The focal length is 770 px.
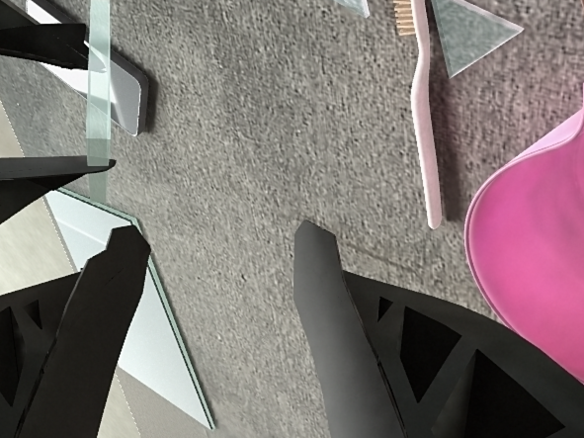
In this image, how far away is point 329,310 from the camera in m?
0.104

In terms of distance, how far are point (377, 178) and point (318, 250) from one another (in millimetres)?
471

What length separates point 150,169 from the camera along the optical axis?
77.0 centimetres

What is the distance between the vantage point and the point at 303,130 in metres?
0.594

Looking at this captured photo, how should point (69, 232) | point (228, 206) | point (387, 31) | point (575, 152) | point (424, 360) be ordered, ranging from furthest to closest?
point (69, 232), point (228, 206), point (387, 31), point (575, 152), point (424, 360)

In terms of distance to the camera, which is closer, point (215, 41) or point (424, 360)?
point (424, 360)

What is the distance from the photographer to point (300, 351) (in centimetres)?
79.6

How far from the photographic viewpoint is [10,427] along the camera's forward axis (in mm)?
68

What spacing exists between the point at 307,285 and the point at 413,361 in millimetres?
25

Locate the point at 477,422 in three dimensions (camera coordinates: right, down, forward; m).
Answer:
(0.020, 0.022, 0.085)

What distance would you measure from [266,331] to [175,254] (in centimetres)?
13.1

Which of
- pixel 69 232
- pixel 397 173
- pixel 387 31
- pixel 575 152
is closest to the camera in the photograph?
pixel 575 152

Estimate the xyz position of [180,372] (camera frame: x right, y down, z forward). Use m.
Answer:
(-0.147, 0.201, 1.010)

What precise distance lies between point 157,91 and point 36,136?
0.907 feet

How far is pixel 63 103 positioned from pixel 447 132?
0.453 m

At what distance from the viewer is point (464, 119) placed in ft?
1.627

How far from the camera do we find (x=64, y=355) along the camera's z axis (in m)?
0.084

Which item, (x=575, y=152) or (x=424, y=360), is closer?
(x=424, y=360)

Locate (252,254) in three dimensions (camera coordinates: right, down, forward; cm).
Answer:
(-3.8, 3.4, 74.5)

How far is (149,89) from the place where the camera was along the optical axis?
68.8 centimetres

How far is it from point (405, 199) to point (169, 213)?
1.013ft

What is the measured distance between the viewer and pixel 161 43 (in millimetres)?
639

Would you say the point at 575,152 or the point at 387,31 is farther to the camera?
the point at 387,31
